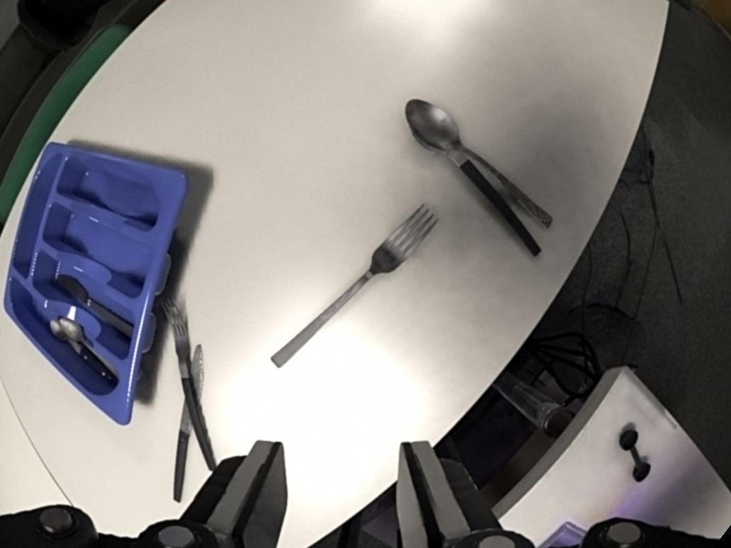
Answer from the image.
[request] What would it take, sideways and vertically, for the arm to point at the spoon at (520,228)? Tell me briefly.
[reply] 0.160 metres to the right and 0.098 metres up.
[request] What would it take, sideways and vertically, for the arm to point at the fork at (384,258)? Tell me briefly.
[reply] 0.032 metres to the right and 0.072 metres up.
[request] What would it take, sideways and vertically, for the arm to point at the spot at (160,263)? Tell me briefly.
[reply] 0.178 metres to the left and 0.064 metres up.
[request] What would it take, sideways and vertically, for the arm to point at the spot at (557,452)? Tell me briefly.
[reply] 0.207 metres to the right and 0.127 metres down.
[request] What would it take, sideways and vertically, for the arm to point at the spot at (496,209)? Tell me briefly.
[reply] 0.138 metres to the right and 0.116 metres up.
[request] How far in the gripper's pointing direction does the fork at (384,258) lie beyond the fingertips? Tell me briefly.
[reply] Approximately 0.212 metres.
